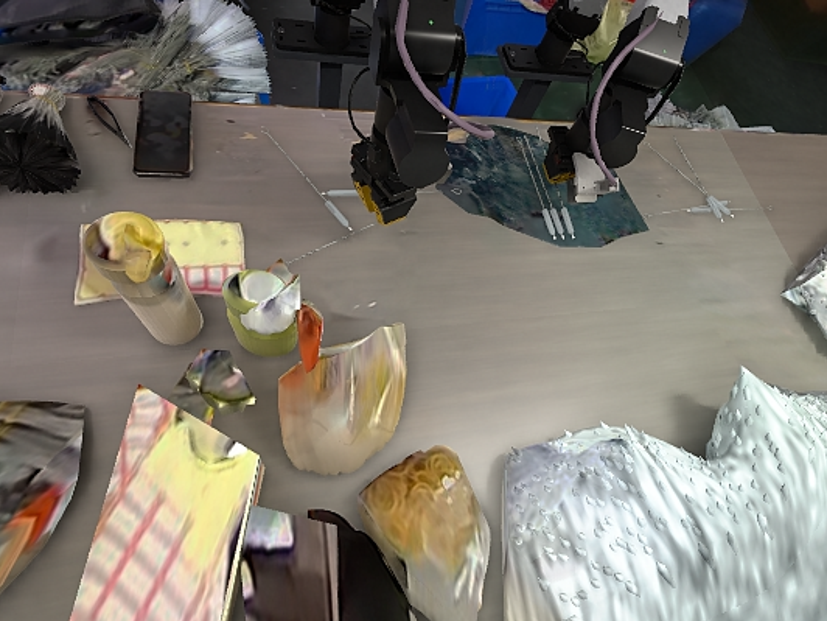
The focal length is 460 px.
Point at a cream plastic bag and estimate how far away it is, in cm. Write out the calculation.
Location: (366, 410)
Edges: (278, 410), (404, 393)
Size in pixels = √((404 − 278)² + (410 − 393)²) = 127 px
Real size ≈ 16.0 cm
Distance = focal length × real size / size in pixels = 460 × 16.0 / 127 = 58.0 cm
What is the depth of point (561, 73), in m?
0.98
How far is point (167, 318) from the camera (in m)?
0.51
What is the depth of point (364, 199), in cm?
64.7
